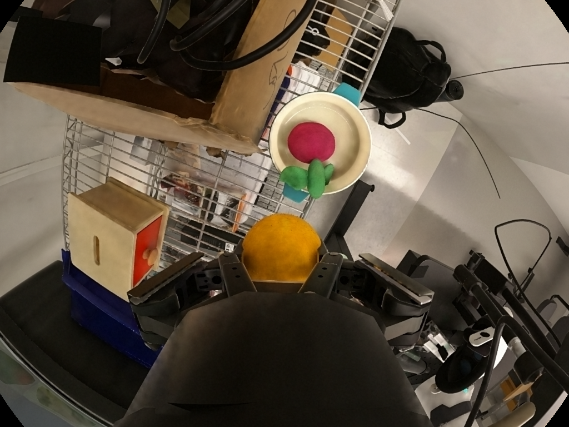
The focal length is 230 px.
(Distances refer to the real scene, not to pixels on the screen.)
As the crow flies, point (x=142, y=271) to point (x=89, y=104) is 30.0 cm.
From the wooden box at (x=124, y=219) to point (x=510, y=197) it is 192.7 cm.
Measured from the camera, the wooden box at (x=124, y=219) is 28.5 cm away.
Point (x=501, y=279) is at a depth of 32.9 cm.
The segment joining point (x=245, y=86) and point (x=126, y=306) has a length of 42.3 cm.
